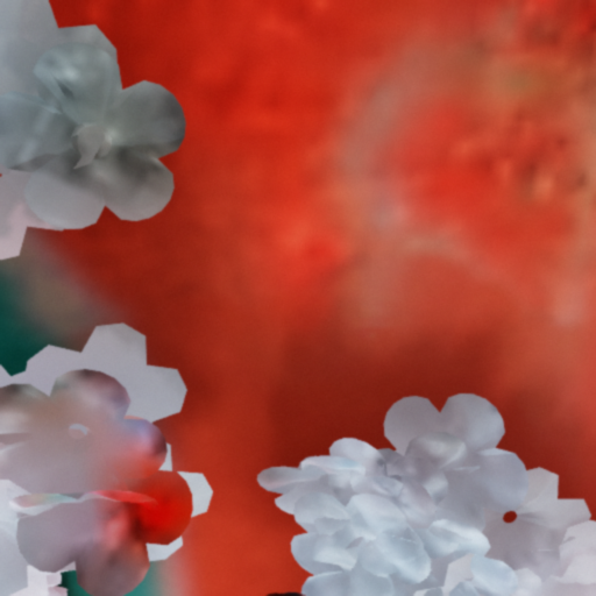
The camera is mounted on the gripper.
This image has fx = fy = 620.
the spot at pixel (189, 115) z distance from camera (millimeters) = 78
distance camera to the spot at pixel (370, 391) (millimeters) = 93
depth reading for the spot at pixel (61, 515) (millimeters) = 79
the spot at pixel (567, 47) depth from viewpoint (millimeters) = 78
camera range to the spot at pixel (210, 268) (millimeters) = 85
camera-to-spot at pixel (213, 198) distance (millimeters) = 82
depth of the spot at pixel (371, 541) (millimeters) = 94
